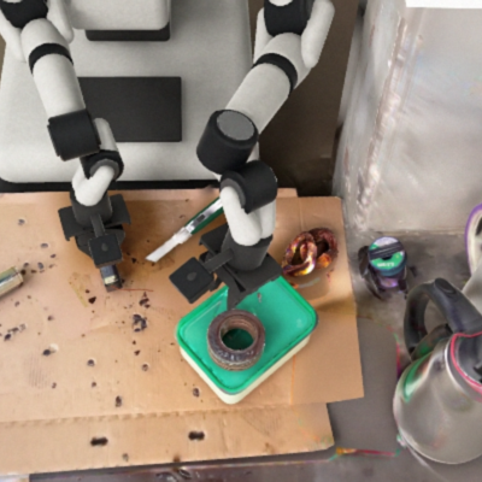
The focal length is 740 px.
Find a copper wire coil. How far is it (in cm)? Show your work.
Position in the image: (311, 263)
Edges: (284, 254), (316, 254)
Apparent size = 316 - 284 = 32 px
True size: about 5.6 cm
Depth = focal length * true size / apparent size = 740 * 5.6 / 32 = 129.5 cm
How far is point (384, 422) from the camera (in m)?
1.147
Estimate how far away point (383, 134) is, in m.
1.101
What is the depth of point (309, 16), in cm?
104.0
